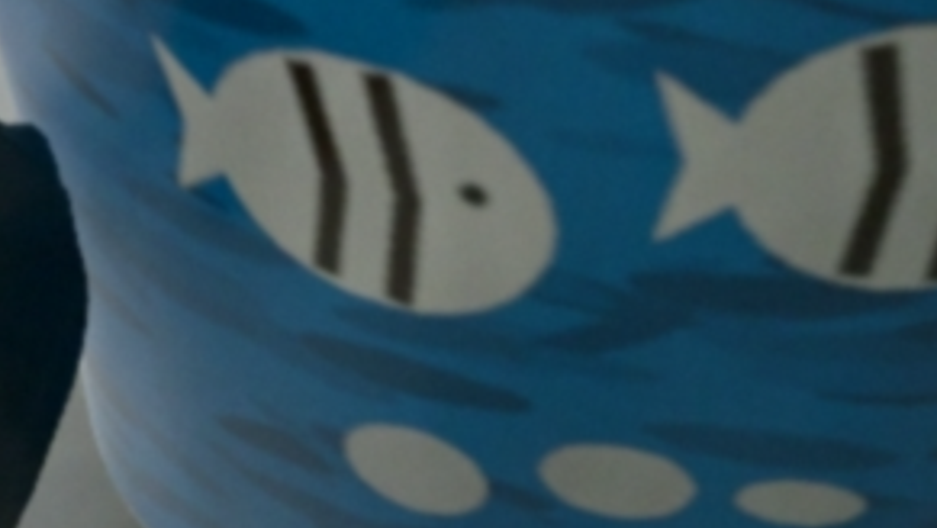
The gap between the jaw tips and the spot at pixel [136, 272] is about 4.8cm.
